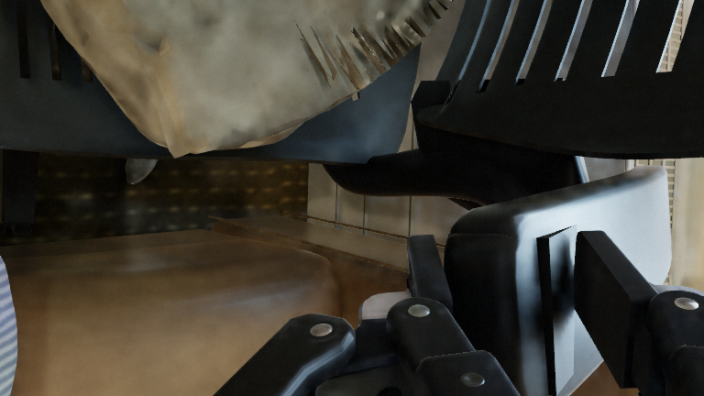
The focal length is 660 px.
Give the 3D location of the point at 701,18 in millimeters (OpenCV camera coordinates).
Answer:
(157, -81, 297)

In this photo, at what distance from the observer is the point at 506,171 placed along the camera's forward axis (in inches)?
13.69

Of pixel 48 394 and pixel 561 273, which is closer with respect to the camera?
pixel 561 273

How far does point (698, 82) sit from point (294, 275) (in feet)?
1.151

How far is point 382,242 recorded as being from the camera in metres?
0.659

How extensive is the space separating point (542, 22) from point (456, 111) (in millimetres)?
216

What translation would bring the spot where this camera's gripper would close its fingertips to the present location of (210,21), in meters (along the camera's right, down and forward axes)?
(-0.111, -0.107, 0.165)

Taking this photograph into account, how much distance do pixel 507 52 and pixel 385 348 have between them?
277mm

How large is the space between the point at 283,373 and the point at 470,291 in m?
0.055

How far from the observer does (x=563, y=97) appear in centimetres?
32.4

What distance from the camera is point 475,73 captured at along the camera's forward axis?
37.5 centimetres

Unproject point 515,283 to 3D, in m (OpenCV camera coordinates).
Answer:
(0.036, 0.019, 0.144)

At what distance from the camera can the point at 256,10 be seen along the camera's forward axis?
13.63 inches

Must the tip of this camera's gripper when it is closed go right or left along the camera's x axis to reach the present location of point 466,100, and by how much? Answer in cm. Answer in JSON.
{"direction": "right", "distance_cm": 2.4}

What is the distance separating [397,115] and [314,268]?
0.152m

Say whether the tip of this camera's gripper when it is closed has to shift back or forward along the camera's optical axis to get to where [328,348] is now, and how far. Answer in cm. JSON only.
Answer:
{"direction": "back", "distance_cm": 5.6}

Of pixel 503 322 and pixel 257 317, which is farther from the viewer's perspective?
pixel 257 317

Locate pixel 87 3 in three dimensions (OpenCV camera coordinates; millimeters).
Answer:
(-126, -93, 315)

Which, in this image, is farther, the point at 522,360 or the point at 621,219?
the point at 621,219

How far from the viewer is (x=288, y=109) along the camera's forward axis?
0.353m

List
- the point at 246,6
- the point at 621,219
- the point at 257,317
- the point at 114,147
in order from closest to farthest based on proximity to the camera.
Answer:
the point at 621,219 → the point at 246,6 → the point at 114,147 → the point at 257,317

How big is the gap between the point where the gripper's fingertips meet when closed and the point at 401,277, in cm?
35.3

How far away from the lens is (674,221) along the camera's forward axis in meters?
0.511

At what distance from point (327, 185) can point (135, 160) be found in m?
0.237

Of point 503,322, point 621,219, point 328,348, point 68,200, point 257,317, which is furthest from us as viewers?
point 68,200

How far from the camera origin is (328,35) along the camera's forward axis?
1.204ft

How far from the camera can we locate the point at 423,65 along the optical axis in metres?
0.656
